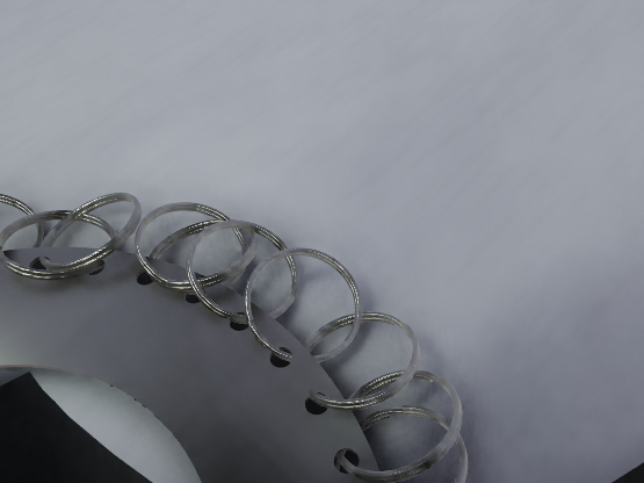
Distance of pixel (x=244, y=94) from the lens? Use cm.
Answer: 16.7 centimeters
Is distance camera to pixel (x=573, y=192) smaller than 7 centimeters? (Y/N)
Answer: N
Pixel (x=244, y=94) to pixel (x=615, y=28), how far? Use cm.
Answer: 10.6 centimeters
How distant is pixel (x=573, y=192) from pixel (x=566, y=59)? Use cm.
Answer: 4.8 centimeters
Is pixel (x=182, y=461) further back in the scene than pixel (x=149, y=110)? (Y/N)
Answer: N
